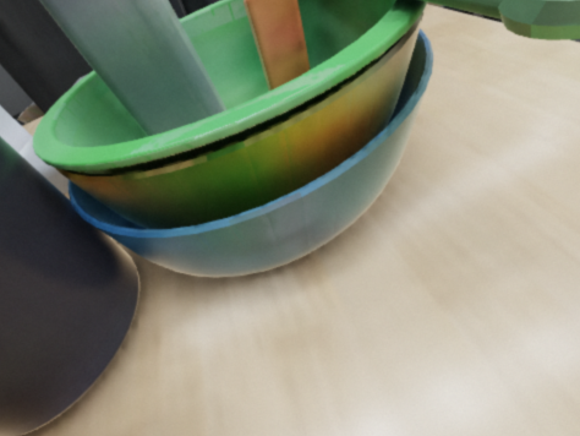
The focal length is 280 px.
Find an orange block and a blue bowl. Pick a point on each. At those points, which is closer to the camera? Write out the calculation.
Orange block: pixel (282, 14), depth ≈ 10.7 cm
Blue bowl: pixel (264, 233), depth ≈ 7.7 cm
Compare the depths: 7.7 < 10.7
Closer to the camera: blue bowl
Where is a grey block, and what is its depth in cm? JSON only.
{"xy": [149, 65], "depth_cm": 10.3}
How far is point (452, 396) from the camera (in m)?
0.070
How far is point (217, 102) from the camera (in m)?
0.119
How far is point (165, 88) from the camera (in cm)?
11.0
